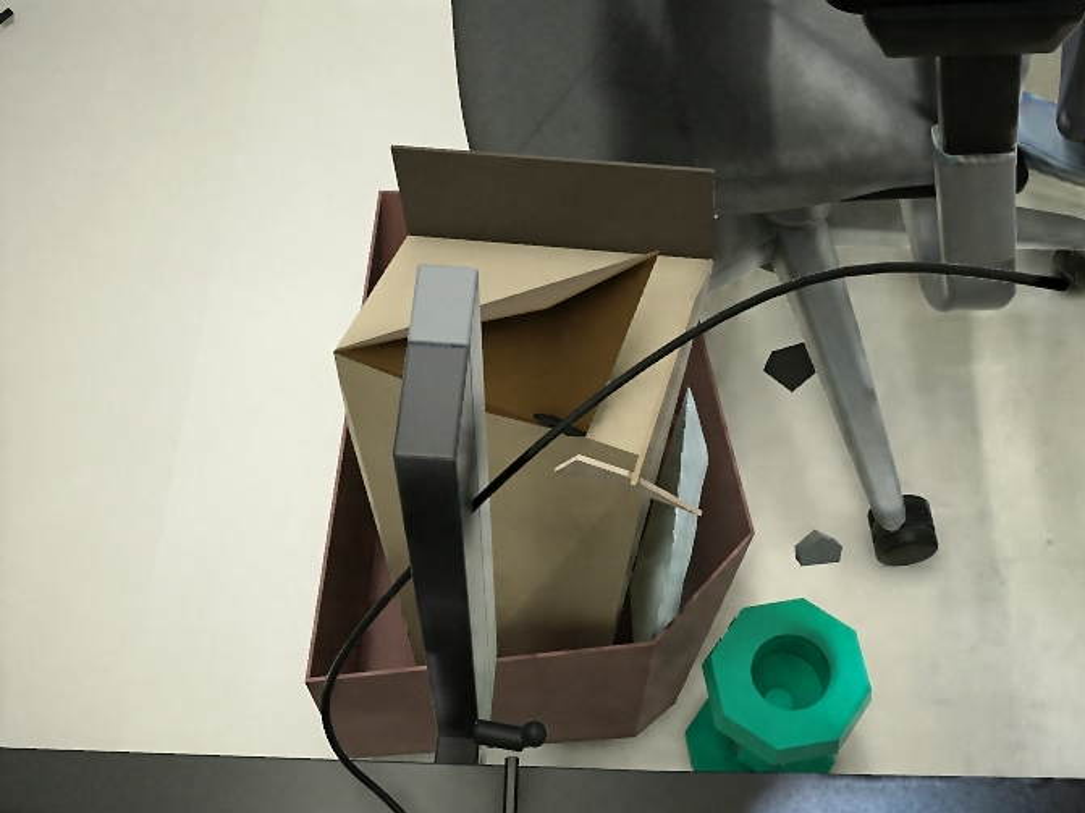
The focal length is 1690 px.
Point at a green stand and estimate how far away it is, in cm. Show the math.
Position in the image: (759, 716)
Edges: (705, 684), (871, 687)
Span in pixels = √((871 - 705)² + (687 - 684)²) = 166 px
Actual span ≈ 13.2 cm
Depth = focal length × actual span / span in pixels = 1690 × 13.2 / 166 = 134.4 cm
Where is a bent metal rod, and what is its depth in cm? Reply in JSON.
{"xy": [511, 771], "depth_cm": 78.3}
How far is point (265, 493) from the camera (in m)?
1.623
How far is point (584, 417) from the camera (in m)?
1.021
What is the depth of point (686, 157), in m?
1.209
